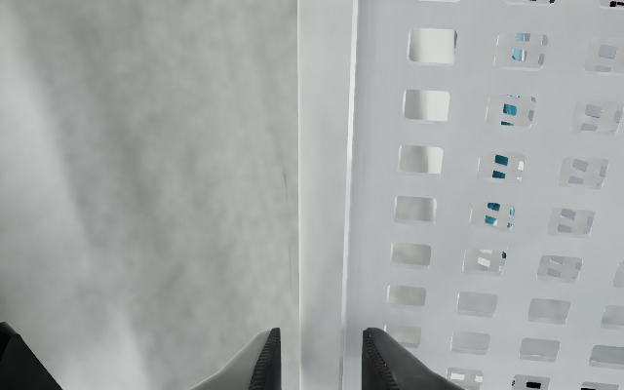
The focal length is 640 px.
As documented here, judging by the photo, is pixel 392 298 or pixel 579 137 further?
pixel 392 298

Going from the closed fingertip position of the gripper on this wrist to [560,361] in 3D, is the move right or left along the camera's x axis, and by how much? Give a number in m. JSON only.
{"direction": "right", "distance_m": 0.049}

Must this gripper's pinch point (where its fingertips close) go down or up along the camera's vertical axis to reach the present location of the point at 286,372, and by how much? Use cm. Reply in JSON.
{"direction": "down", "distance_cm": 3.5}

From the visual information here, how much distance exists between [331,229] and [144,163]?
0.055 meters

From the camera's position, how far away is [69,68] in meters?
0.120

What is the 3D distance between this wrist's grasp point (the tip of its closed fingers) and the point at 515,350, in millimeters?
41

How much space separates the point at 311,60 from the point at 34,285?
0.212 ft

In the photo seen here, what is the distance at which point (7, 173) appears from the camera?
0.108m

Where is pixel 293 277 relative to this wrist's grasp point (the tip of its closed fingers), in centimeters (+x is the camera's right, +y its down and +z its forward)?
(-0.8, 0.3, 9.0)

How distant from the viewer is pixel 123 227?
136 millimetres

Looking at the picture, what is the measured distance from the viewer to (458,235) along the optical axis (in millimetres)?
118

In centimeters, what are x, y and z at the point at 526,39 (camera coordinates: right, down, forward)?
(32.6, -23.7, 96.7)

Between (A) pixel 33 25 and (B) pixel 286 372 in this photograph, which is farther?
(B) pixel 286 372

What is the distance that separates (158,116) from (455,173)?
7.1 centimetres

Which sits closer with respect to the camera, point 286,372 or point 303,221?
point 303,221

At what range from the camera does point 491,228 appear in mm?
117

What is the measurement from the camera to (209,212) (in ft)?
0.545

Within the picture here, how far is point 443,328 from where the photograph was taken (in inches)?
5.08

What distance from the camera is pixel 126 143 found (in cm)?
13.6

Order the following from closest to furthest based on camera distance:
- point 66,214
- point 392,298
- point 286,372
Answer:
point 66,214
point 286,372
point 392,298

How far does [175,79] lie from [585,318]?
0.339ft

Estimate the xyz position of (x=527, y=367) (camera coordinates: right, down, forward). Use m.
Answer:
(0.045, 0.036, 0.131)

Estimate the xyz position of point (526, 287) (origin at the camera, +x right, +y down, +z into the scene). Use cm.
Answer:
(4.1, 1.8, 12.1)

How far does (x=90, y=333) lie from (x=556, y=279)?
0.302ft

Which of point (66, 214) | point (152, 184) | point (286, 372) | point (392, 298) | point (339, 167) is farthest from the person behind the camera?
point (392, 298)

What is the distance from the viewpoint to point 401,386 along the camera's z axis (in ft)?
0.279

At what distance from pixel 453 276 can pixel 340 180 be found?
0.117 ft
